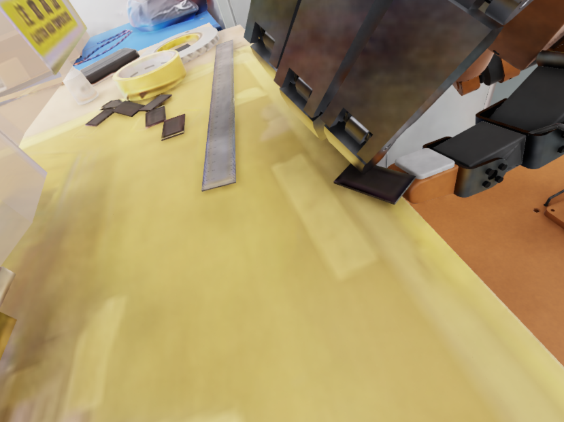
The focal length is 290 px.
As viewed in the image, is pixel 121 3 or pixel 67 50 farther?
pixel 121 3

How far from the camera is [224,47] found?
398 millimetres

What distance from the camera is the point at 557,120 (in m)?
0.17

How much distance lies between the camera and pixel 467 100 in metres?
1.08

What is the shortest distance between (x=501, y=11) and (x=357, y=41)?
0.05 meters

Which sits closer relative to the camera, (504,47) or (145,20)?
(504,47)

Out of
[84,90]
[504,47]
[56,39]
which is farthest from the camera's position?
[84,90]

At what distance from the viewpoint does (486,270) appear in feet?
2.04

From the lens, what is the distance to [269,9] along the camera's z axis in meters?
0.14

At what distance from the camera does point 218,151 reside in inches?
9.17

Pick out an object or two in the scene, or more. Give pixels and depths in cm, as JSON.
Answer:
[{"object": "small white bottle", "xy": [80, 94], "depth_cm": 37.7}, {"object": "grey plastic bag", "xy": [153, 18], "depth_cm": 60.6}, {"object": "flat light grey ring", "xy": [197, 49], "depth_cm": 39.8}, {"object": "grey metal ruler", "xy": [222, 117], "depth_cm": 26.9}, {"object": "yellow tape roll", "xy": [162, 77], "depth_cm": 33.3}]

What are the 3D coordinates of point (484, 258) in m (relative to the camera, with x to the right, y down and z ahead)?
(0.401, 0.092, 0.639)

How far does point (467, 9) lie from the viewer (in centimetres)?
9.2

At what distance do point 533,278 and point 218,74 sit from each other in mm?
662

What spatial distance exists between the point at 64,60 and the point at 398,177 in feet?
0.62

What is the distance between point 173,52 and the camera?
36.1 cm

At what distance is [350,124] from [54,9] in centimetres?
16.9

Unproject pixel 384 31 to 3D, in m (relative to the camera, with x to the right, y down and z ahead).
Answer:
(0.036, -0.065, 0.106)
